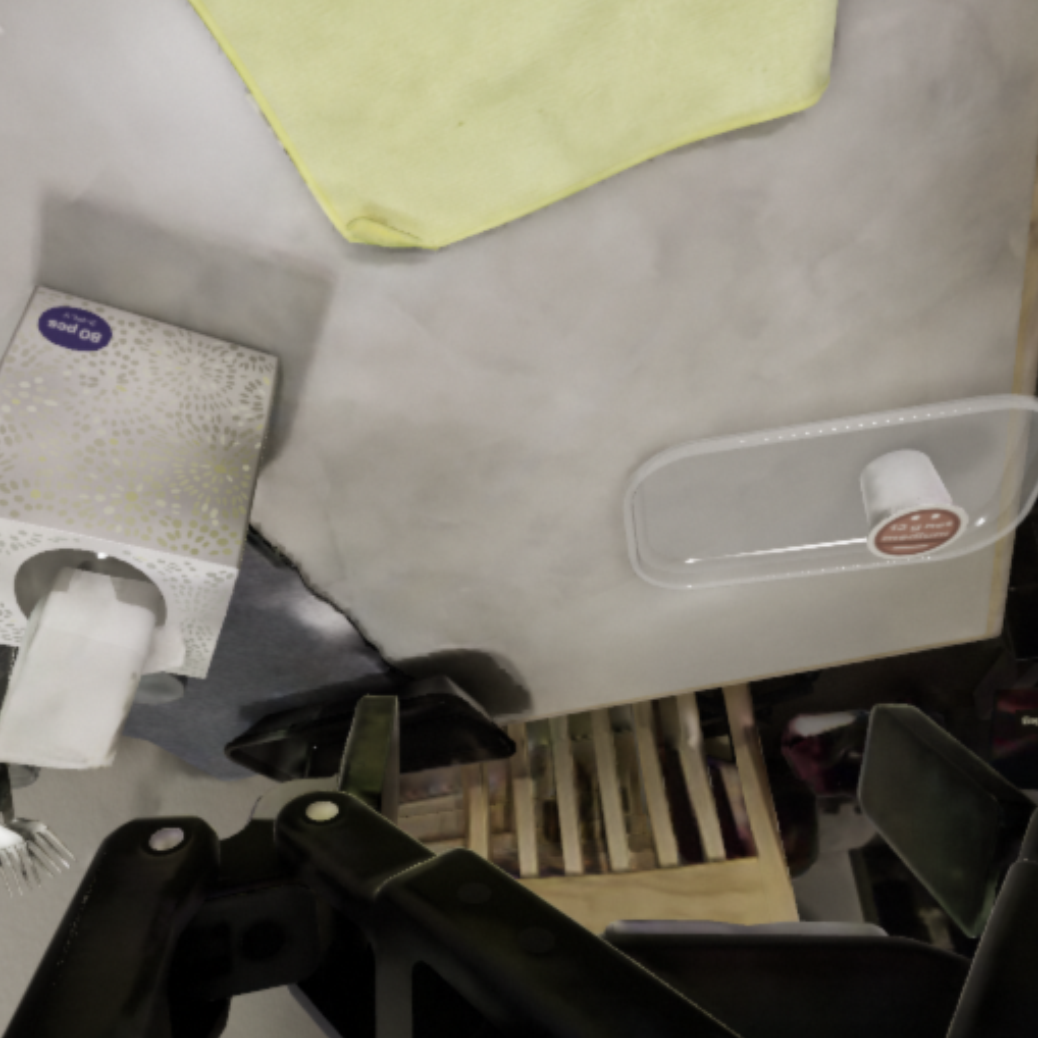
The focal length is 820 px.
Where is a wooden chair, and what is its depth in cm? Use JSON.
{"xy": [765, 886], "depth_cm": 99.4}
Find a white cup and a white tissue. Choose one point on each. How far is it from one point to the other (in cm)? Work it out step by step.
White cup: at (912, 516), depth ≈ 43.8 cm
White tissue: at (96, 661), depth ≈ 34.9 cm
Offset in the image plane ≈ 40.0 cm
Depth offset = 43.8 − 34.9 = 8.9 cm
Total distance = √(offset in the image plane² + depth offset²) = √(40.0² + 8.9²) = 41.0 cm
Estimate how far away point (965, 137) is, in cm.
31.8
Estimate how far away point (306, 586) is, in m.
0.58
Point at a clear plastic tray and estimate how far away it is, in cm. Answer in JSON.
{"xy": [722, 494], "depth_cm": 49.8}
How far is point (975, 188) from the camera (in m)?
0.34
